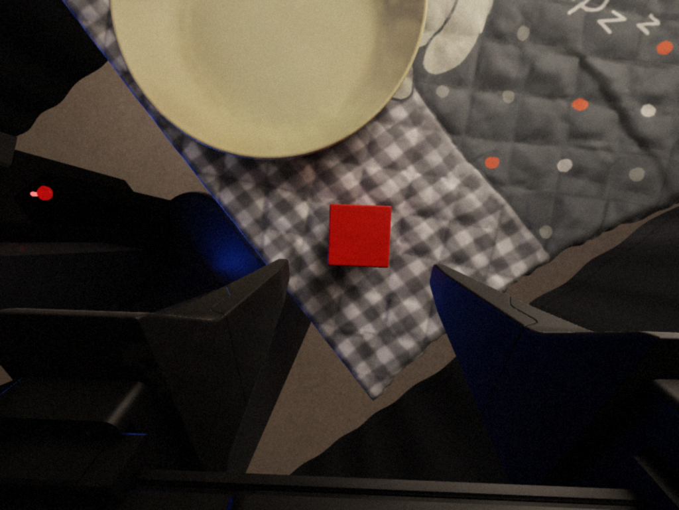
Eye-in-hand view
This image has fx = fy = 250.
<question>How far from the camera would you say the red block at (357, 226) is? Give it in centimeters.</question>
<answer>approximately 13 cm</answer>
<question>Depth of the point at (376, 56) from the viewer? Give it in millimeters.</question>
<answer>approximately 171 mm</answer>
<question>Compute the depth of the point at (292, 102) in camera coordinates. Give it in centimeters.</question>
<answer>approximately 18 cm</answer>
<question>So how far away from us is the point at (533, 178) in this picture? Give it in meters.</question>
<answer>approximately 0.18 m</answer>
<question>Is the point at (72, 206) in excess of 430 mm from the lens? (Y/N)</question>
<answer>Y</answer>
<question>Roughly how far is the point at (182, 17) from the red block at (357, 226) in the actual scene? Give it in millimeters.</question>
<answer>approximately 201 mm</answer>
